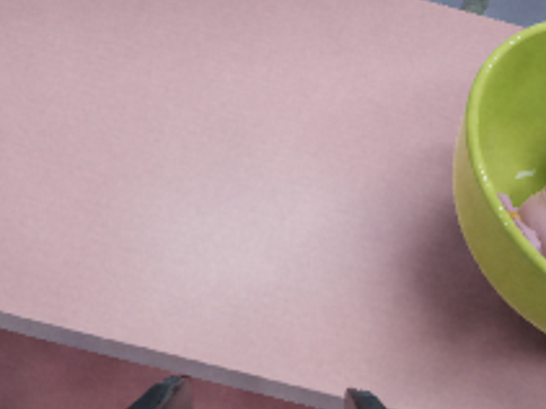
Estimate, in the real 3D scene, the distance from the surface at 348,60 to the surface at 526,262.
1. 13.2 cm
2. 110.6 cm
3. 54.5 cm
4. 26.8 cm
1. 13.2 cm
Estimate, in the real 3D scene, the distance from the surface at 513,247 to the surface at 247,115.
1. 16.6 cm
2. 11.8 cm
2. 11.8 cm
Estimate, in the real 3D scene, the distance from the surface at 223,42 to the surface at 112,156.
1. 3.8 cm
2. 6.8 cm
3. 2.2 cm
2. 6.8 cm
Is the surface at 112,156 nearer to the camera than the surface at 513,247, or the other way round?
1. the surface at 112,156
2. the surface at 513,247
2. the surface at 513,247
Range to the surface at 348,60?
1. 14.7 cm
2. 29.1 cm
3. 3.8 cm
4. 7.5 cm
2. 29.1 cm
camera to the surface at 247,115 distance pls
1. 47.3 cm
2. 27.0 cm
2. 27.0 cm
